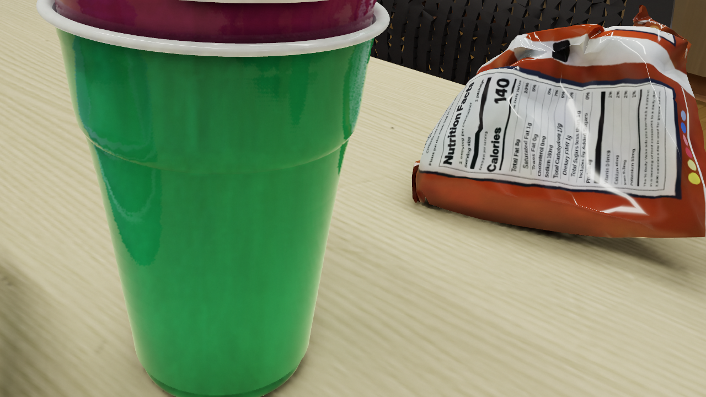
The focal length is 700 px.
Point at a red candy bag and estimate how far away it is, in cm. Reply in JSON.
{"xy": [636, 139], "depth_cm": 31.6}
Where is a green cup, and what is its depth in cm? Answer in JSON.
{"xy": [202, 304], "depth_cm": 19.7}
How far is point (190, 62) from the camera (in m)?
0.156
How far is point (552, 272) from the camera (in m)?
0.307
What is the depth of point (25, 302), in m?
0.261
